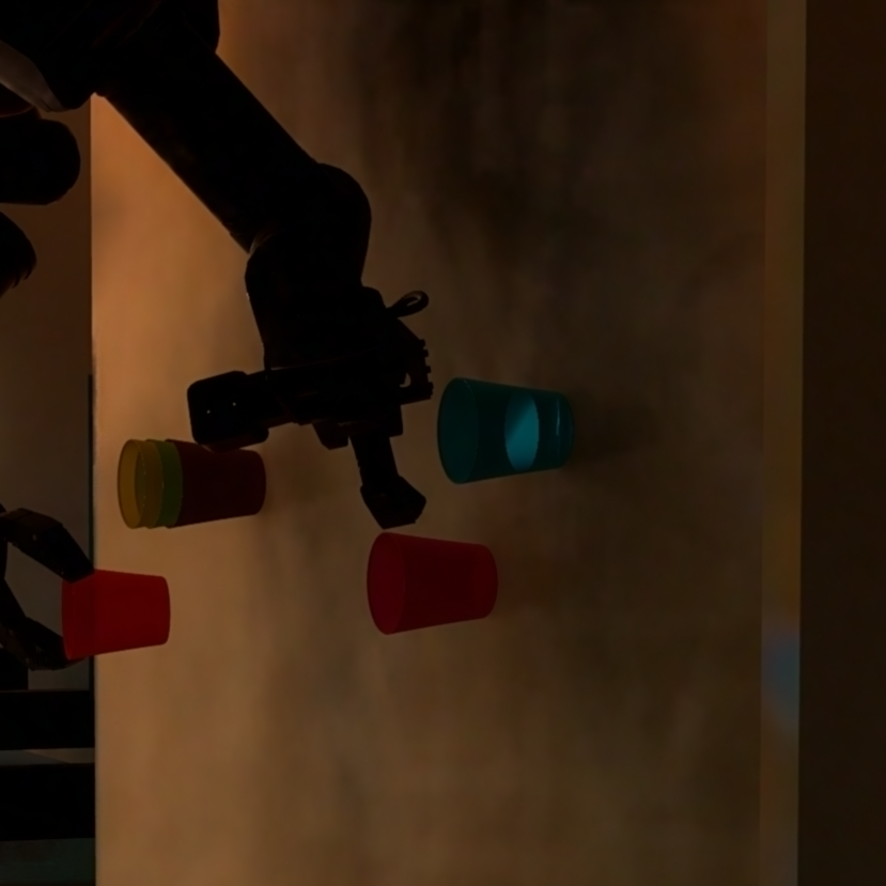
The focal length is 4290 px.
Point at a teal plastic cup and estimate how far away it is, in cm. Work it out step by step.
Position in the image: (531, 437)
Edge pixels: (437, 430), (573, 430)
Apparent size = 573 - 437 = 136 px
Real size ≈ 10.7 cm
Distance = focal length · real size / apparent size = 4290 · 10.7 / 136 = 337.5 cm
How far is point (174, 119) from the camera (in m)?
2.842
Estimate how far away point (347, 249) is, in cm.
284.2
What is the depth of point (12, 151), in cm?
376.0
